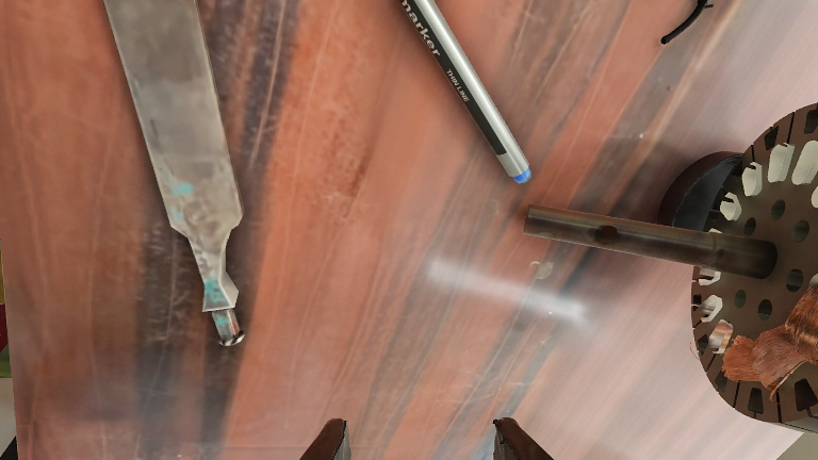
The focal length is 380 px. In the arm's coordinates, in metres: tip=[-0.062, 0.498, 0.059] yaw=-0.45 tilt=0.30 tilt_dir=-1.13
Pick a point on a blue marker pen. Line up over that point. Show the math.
Blue marker pen: pixel (454, 64)
Spot straight below the gripper: (372, 260)
Gap right in the picture ≈ 0.033 m
Gap up in the picture ≈ 0.088 m
Picture right, in the arm's axes = (cos(yaw), sin(yaw)) = (cos(-0.45), sin(-0.45)) = (0.900, -0.435)
Picture up, in the arm's axes = (-sin(yaw), cos(yaw)) = (0.435, 0.900)
Move = gap right * picture right + gap up * picture up = 0.033 * (0.900, -0.435) + 0.088 * (0.435, 0.900) = (0.068, 0.065) m
New position = tip + move = (-0.062, 0.498) + (0.068, 0.065) = (0.006, 0.563) m
Length of the move = sqrt(0.068^2 + 0.065^2) = 0.094 m
Lined up to begin with (within 0.02 m)? 0.094 >= 0.02, so no
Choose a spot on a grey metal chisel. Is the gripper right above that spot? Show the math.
Grey metal chisel: pixel (198, 179)
Spot straight below the gripper: (372, 260)
Gap right in the picture ≈ -0.065 m
Gap up in the picture ≈ 0.049 m
Picture right, in the arm's axes = (cos(yaw), sin(yaw)) = (cos(-0.45), sin(-0.45)) = (0.900, -0.435)
Picture up, in the arm's axes = (-sin(yaw), cos(yaw)) = (0.435, 0.900)
Move = gap right * picture right + gap up * picture up = -0.065 * (0.900, -0.435) + 0.049 * (0.435, 0.900) = (-0.037, 0.072) m
New position = tip + move = (-0.062, 0.498) + (-0.037, 0.072) = (-0.099, 0.570) m
Length of the move = sqrt((-0.037)^2 + 0.072^2) = 0.081 m
Lined up (within 0.02 m)? 0.081 >= 0.02, so no
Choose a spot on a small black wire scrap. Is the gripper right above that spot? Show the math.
Small black wire scrap: pixel (700, 3)
Spot straight below the gripper: (372, 260)
Gap right in the picture ≈ 0.146 m
Gap up in the picture ≈ 0.109 m
Picture right, in the arm's axes = (cos(yaw), sin(yaw)) = (cos(-0.45), sin(-0.45)) = (0.900, -0.435)
Picture up, in the arm's axes = (-sin(yaw), cos(yaw)) = (0.435, 0.900)
Move = gap right * picture right + gap up * picture up = 0.146 * (0.900, -0.435) + 0.109 * (0.435, 0.900) = (0.179, 0.035) m
New position = tip + move = (-0.062, 0.498) + (0.179, 0.035) = (0.117, 0.533) m
Length of the move = sqrt(0.179^2 + 0.035^2) = 0.182 m
Lined up (within 0.02 m)? 0.182 >= 0.02, so no
